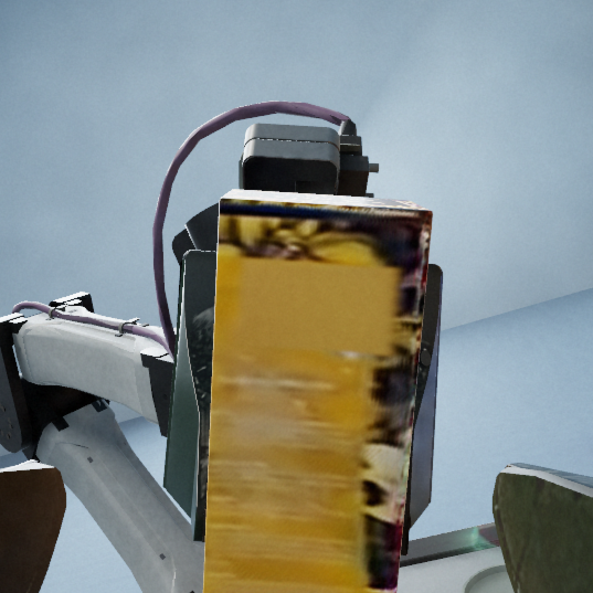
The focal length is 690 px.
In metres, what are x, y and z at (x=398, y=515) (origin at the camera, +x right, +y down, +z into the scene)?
(0.025, 0.054, 0.171)

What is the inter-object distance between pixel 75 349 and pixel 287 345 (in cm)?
39.2

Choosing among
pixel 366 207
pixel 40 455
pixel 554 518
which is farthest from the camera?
pixel 40 455

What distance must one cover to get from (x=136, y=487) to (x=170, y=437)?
31.7 cm

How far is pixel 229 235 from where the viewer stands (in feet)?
0.524

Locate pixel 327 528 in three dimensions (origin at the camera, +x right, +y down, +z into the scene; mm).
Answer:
(8, 58, 172)

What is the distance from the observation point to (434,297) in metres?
0.287

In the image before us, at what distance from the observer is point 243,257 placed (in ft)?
0.527

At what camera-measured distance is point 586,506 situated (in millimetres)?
92

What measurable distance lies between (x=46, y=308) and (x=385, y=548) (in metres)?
0.453

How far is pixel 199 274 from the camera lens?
28.7 centimetres

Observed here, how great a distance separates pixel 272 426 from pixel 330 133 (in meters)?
0.167

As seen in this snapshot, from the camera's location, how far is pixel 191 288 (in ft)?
0.934

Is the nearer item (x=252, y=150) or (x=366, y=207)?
(x=366, y=207)

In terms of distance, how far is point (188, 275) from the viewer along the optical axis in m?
0.286

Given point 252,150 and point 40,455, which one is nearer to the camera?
point 252,150

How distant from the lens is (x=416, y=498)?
0.259 m
